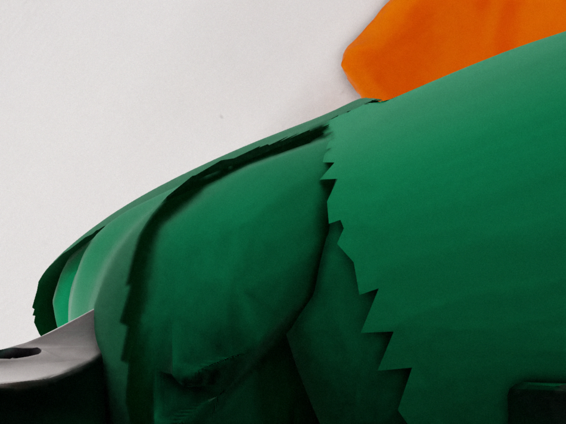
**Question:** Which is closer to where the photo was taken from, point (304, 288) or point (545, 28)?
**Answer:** point (304, 288)

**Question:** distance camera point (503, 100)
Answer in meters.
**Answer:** around 0.070 meters

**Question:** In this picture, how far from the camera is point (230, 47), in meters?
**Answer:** around 0.349 meters

